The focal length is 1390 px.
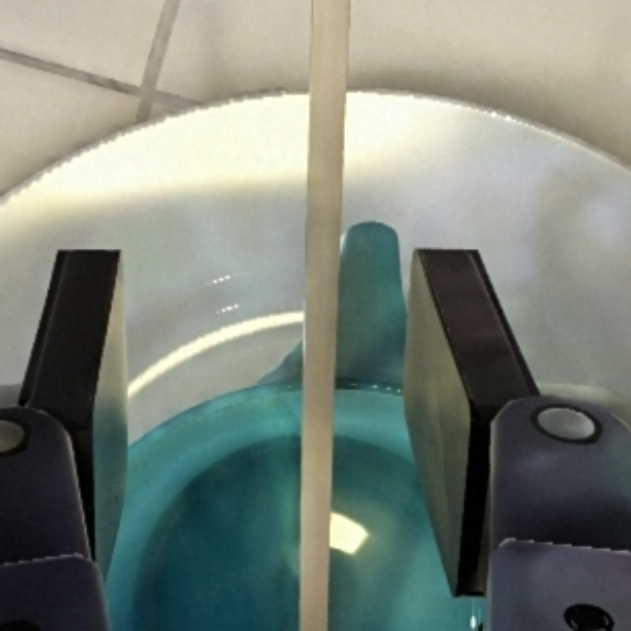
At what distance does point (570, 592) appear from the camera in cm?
9.1

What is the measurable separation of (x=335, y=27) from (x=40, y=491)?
3.13 inches

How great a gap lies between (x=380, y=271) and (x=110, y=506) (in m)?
0.08

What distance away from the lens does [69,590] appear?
0.09 m

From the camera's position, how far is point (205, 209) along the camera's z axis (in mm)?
259

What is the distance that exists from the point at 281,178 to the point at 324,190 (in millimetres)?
79

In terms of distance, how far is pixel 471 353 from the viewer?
13.4 cm

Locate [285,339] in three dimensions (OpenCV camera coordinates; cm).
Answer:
(-0.6, 0.5, 27.2)

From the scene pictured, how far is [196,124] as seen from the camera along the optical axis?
0.25m

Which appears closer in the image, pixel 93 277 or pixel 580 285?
pixel 93 277

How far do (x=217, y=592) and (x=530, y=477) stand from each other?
0.545 ft

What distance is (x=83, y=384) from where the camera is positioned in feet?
0.41

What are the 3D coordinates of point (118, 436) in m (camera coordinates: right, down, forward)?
(-0.020, 0.012, 0.143)

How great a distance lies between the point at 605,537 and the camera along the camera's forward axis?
103 mm

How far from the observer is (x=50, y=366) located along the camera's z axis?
0.13 meters

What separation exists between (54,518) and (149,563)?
164mm

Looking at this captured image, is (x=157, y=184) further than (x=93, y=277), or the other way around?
(x=157, y=184)

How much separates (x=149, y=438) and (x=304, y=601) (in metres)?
0.04

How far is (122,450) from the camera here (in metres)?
0.15

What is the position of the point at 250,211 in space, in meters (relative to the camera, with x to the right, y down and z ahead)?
(-0.012, -0.020, 0.260)
